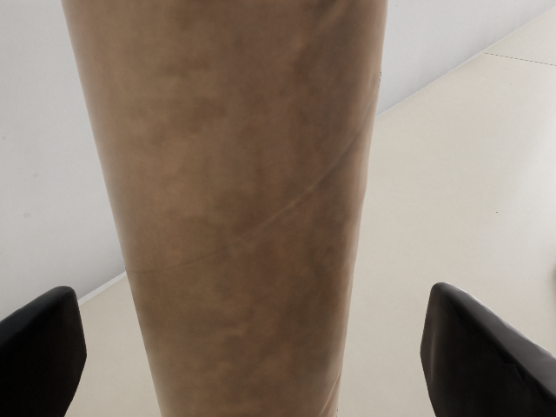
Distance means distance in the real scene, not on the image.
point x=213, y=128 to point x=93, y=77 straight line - 0.019m
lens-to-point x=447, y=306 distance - 0.095m
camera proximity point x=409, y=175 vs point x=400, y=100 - point x=409, y=175
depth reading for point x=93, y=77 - 0.064m
